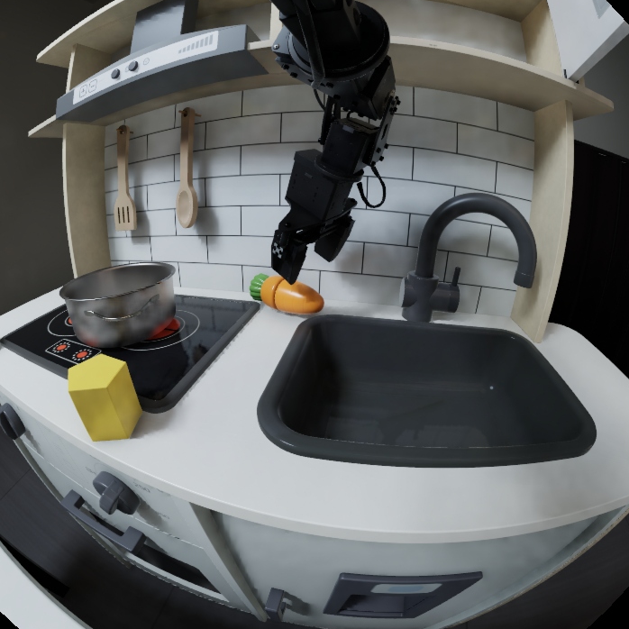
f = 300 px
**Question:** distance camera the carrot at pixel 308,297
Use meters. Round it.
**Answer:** roughly 0.29 m

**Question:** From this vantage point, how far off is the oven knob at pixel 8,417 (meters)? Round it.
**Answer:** roughly 0.17 m

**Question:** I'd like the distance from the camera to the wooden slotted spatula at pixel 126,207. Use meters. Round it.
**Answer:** roughly 0.33 m

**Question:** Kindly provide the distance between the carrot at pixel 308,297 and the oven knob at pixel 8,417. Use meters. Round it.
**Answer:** roughly 0.35 m

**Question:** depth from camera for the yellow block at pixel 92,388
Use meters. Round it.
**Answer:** roughly 0.12 m

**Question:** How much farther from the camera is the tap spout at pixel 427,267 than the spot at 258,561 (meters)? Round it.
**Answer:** roughly 0.11 m

